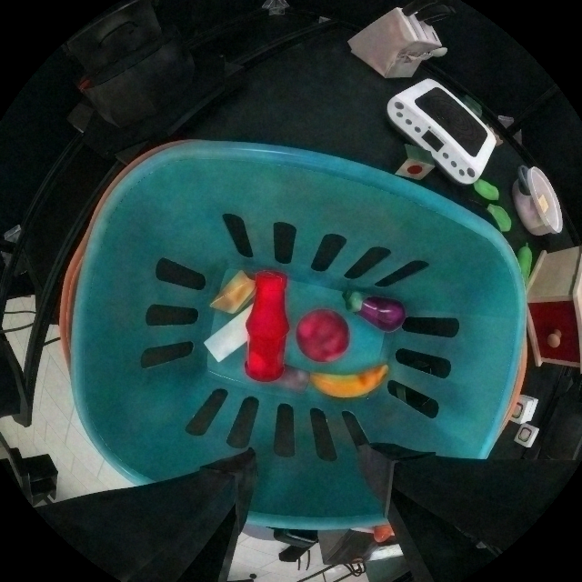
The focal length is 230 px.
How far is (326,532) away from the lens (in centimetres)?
54.3

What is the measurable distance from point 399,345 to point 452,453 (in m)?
0.11

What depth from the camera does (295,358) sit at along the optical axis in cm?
20.8

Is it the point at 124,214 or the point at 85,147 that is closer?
the point at 124,214

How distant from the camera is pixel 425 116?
20.5 cm

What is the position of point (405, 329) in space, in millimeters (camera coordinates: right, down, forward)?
(117, 40, 217)

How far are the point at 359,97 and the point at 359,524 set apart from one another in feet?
1.42

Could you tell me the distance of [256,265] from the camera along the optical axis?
21.0 cm

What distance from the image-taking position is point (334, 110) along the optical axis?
0.764 ft

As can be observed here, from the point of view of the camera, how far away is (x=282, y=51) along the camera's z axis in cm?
24.2

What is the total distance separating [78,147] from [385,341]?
52.3 cm

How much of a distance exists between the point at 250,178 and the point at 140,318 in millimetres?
106

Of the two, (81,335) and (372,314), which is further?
(372,314)

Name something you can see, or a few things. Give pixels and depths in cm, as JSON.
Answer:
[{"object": "ketchup", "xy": [272, 315], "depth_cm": 14.2}, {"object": "white knife holder", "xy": [386, 49], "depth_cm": 18.9}, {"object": "white induction cooker", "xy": [448, 141], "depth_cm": 20.4}, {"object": "orange brown food", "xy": [328, 382], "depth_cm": 18.9}]

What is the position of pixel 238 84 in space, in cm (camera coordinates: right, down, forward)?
(-6.7, -26.4, 20.8)

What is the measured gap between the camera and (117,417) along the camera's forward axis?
0.315 ft

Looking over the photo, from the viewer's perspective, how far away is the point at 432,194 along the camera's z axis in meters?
0.09
